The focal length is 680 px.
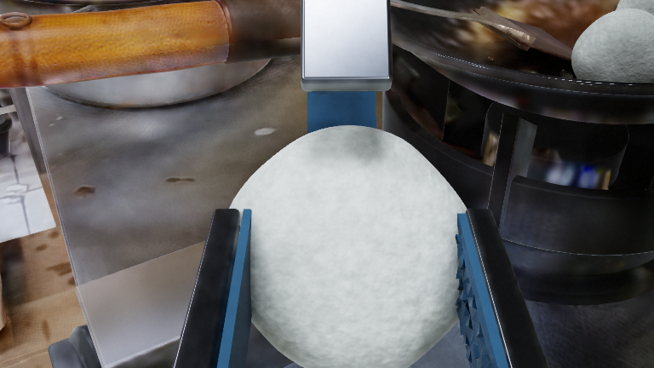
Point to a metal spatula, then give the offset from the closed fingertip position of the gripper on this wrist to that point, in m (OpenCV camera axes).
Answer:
(503, 29), offset (0.113, -0.118, 0.291)

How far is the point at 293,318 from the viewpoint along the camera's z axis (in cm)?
15.0

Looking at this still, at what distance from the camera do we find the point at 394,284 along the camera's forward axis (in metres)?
0.149

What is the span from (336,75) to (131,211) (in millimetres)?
471

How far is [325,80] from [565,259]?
1.240 ft

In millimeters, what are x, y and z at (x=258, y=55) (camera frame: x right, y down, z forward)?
(-38, -70, 371)

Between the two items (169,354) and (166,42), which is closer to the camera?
(166,42)

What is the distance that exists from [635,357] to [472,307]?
374 millimetres

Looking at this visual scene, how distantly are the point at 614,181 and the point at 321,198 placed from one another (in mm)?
445

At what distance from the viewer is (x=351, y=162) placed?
0.514 feet

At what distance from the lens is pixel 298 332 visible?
15.1 cm

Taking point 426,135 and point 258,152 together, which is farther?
point 258,152

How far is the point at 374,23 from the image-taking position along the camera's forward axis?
5.72 inches

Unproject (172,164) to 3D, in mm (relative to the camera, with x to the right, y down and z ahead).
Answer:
(-144, -18, 632)

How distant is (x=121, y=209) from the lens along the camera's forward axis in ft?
1.910

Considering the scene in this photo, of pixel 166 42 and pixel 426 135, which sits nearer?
pixel 166 42

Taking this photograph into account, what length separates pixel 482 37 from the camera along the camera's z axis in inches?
20.64

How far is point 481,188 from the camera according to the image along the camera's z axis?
0.440 metres
